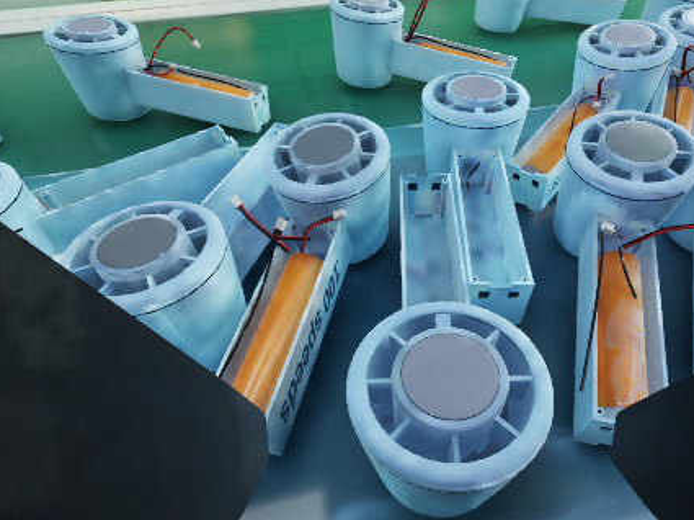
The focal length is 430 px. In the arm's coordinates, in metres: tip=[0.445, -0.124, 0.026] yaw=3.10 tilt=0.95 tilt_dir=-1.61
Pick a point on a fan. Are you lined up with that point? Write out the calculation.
Fan: at (106, 51)
Going straight down, the gripper lands at: (435, 464)
Error right in the image ~ -0.214 m
Error up in the image ~ 0.288 m
Image right, in the arm's axes = (cos(yaw), sin(yaw)) = (cos(3.10), sin(3.10)) = (-0.999, 0.042)
Image up, in the arm's axes = (-sin(yaw), cos(yaw)) = (-0.042, -0.999)
Move = error right * image right + error up * image up = -0.214 * (-0.999, 0.042) + 0.288 * (-0.042, -0.999) = (0.202, -0.297) m
New position = tip + move = (0.445, -0.124) + (0.202, -0.297) = (0.647, -0.421) m
Length of the move = sqrt(0.202**2 + (-0.297)**2) = 0.359 m
Lined up (within 0.02 m)? 0.359 >= 0.02, so no
